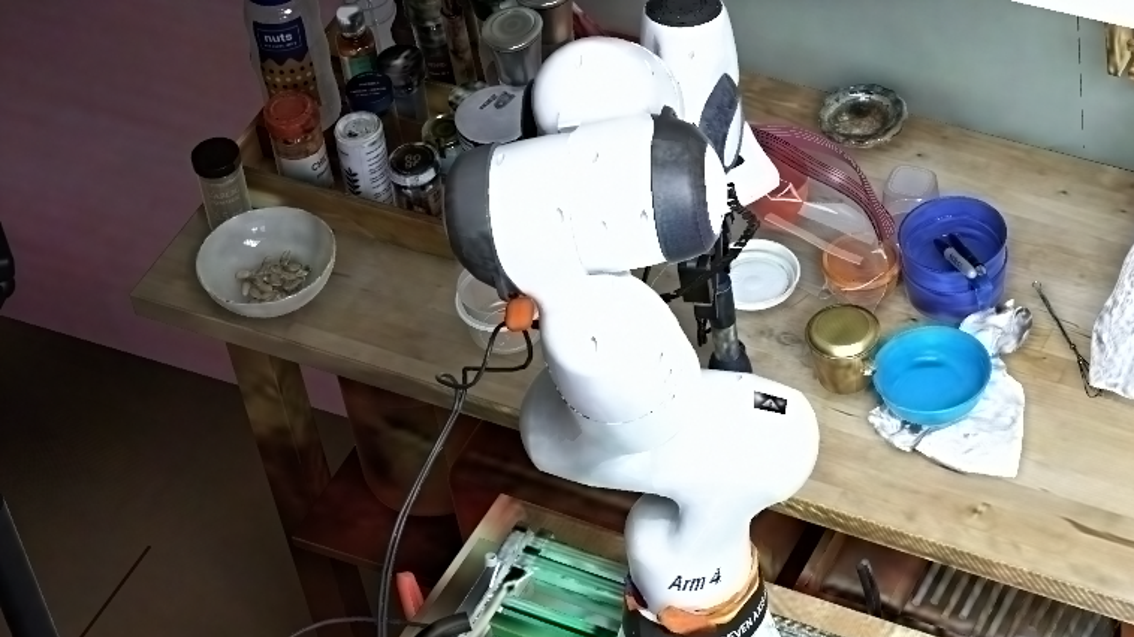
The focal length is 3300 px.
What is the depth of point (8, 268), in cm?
299.5
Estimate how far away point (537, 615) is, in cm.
308.5
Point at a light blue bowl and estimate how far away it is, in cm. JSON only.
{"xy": [953, 370], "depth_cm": 323.3}
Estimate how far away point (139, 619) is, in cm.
430.9
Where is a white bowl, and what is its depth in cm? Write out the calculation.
Pixel: (308, 234)
Edges: (196, 261), (334, 261)
Size in pixels = 334 - 196 = 138 px
True size ≈ 14.7 cm
Depth = focal length × true size / size in pixels = 3300 × 14.7 / 138 = 351.5 cm
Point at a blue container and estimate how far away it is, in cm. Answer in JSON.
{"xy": [929, 305], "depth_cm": 326.7}
